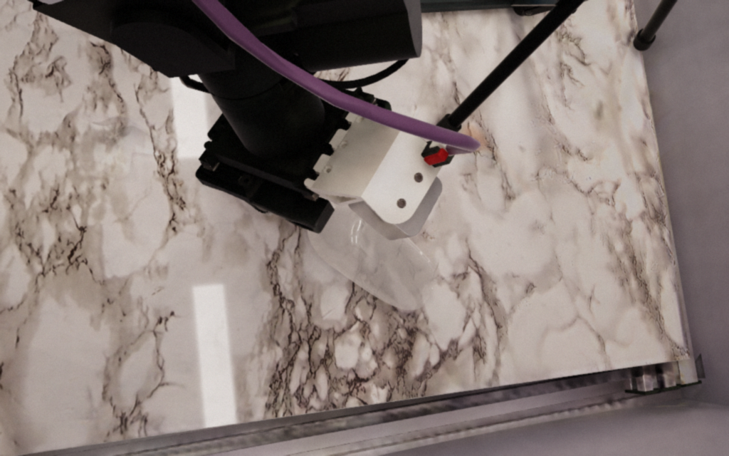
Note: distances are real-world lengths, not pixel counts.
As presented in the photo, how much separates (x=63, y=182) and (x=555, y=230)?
440 millimetres

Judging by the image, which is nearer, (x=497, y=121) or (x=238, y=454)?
(x=238, y=454)

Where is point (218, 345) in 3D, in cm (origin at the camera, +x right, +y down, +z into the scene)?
(-11.5, 9.3, 50.8)

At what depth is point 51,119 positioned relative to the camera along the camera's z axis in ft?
1.619

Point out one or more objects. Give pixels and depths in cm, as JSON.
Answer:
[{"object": "black tripod stand", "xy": [527, 44], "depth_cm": 51.5}]

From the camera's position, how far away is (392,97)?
595 millimetres

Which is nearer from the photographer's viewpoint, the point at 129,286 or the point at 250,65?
the point at 250,65

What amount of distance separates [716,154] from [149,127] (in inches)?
21.25

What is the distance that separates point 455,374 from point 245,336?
19.0cm

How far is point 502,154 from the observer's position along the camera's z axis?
0.625 m

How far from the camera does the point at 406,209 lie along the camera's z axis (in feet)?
1.209

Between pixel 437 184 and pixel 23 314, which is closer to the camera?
pixel 437 184

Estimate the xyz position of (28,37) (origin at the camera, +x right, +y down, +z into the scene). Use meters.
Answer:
(-0.258, -0.147, 0.497)

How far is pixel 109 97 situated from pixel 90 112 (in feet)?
0.064

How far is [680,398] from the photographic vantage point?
70.6 centimetres

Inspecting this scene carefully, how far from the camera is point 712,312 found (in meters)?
0.660

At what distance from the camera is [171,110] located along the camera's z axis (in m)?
0.525

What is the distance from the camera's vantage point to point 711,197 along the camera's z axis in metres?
0.654
